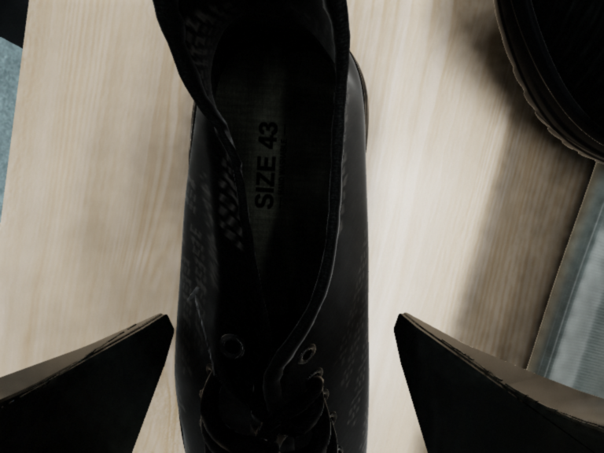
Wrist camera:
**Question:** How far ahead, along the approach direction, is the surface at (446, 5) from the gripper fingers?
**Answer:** 0.138 meters.

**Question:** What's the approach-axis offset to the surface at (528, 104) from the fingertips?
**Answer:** 0.108 meters.

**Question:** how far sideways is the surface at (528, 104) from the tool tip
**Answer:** Right by 0.131 meters.

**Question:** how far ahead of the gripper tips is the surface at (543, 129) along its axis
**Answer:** 0.100 meters.

